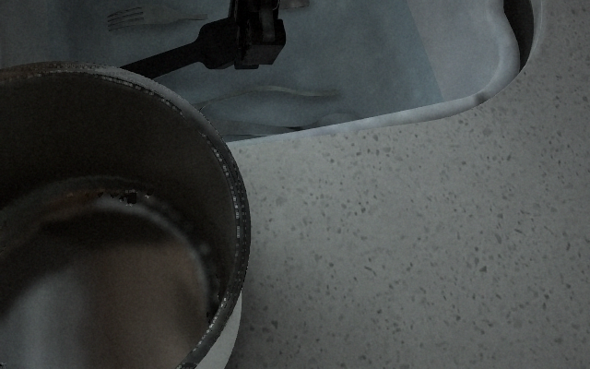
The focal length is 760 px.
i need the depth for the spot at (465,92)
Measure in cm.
Roughly 60.9 cm
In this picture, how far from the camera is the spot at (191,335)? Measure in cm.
Roughly 40.3 cm
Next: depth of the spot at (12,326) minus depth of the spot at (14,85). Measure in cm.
Roughly 5.5 cm
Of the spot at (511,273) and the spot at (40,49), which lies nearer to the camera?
The spot at (511,273)
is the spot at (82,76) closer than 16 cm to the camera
No
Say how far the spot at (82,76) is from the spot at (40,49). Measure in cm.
Roughly 29.5 cm
